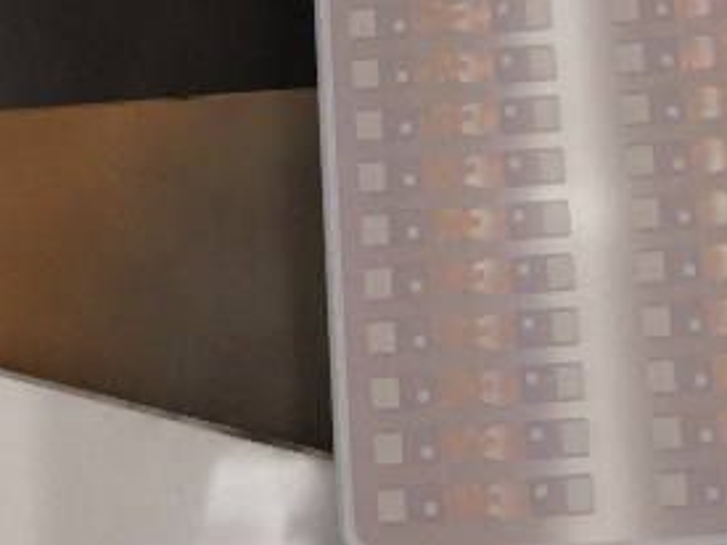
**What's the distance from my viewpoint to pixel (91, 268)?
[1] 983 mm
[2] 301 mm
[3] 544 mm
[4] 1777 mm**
1

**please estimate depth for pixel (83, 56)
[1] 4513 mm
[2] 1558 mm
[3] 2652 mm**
2

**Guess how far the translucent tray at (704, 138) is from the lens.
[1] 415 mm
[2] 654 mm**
2

